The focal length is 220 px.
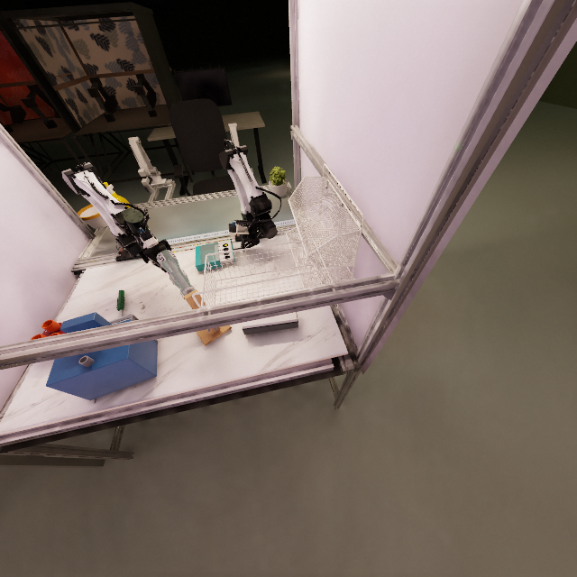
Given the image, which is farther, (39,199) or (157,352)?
(39,199)

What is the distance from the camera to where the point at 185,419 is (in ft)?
4.278

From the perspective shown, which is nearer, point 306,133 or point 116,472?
point 306,133

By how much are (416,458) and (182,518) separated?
119.4cm

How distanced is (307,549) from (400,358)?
3.556 ft

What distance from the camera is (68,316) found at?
2.929ft

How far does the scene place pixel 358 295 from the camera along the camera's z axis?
42.2 centimetres

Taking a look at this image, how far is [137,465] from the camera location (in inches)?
46.28

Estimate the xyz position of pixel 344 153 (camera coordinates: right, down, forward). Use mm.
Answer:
(153, -366, 590)

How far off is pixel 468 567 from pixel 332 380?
2.867ft

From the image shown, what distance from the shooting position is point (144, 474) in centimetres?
114.9

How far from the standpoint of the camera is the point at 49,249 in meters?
0.983

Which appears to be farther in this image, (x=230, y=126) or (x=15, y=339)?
(x=230, y=126)

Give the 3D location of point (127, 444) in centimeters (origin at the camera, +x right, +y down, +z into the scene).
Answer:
(-92.1, 89.0, 124.1)

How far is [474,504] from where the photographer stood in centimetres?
101.4

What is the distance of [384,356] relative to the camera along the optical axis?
1.482 meters

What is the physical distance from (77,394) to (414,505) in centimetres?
145.6
